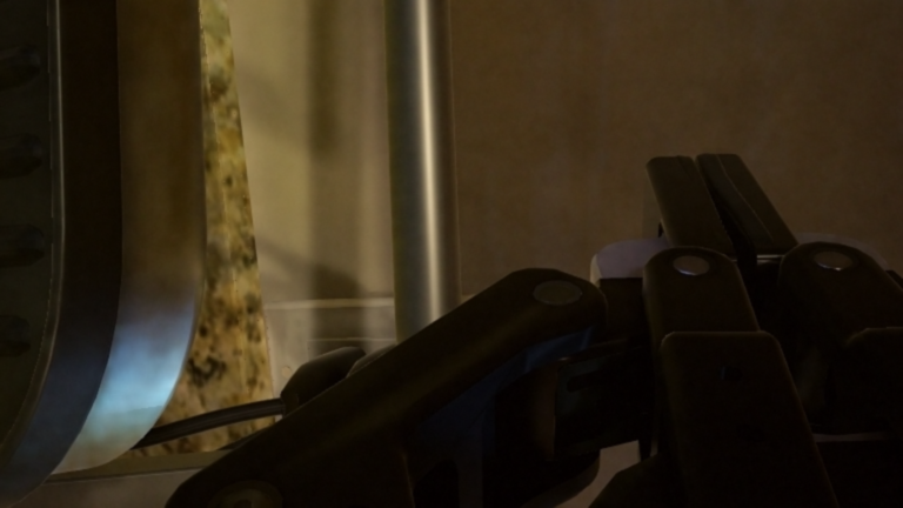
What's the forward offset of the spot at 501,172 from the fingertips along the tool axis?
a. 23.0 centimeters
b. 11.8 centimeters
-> a. 23.0 centimeters
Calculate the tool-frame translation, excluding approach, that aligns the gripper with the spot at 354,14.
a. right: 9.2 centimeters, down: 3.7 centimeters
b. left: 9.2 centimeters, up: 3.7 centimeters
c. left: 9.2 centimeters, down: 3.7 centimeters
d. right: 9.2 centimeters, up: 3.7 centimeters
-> c. left: 9.2 centimeters, down: 3.7 centimeters
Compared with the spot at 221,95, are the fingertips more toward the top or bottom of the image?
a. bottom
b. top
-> a. bottom
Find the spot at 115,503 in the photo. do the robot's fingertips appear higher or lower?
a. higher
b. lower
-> a. higher
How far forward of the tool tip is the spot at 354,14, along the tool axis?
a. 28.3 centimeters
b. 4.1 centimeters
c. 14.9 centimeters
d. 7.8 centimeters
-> a. 28.3 centimeters
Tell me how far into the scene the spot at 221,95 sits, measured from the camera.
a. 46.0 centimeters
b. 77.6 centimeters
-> a. 46.0 centimeters
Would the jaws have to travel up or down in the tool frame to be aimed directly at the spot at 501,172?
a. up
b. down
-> b. down
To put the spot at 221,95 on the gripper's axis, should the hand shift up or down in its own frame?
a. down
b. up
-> a. down
